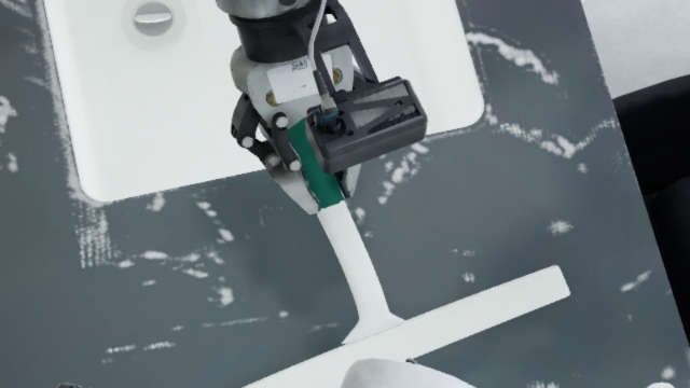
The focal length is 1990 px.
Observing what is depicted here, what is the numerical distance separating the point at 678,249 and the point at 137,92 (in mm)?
700

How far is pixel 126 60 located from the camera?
1.625 metres

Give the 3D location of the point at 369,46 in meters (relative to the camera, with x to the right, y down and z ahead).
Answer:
(0.020, -0.121, 1.633)

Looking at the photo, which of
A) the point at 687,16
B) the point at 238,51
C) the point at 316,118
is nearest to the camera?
the point at 316,118

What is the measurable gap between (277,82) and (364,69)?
0.262ft

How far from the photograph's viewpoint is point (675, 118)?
6.640 ft

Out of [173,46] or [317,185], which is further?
[173,46]

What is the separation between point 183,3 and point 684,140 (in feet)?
2.159

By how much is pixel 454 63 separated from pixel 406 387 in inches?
25.57

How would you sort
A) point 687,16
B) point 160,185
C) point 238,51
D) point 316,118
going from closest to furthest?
point 316,118 < point 238,51 < point 160,185 < point 687,16

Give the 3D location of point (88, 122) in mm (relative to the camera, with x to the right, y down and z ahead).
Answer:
(-203, -57, 1575)

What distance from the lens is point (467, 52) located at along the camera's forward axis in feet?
4.783

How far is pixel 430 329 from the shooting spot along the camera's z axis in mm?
1310

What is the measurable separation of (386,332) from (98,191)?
337 millimetres

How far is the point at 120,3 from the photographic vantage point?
164.5 centimetres

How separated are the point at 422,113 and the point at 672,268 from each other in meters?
0.961

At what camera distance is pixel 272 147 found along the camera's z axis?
129.3 centimetres

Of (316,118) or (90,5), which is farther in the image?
(90,5)

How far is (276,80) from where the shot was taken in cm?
125.3

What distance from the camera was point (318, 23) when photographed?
46.71 inches

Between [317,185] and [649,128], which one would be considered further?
[649,128]

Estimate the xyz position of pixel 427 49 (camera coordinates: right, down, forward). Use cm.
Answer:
(6.6, -11.6, 159.1)

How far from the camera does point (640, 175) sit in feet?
7.042
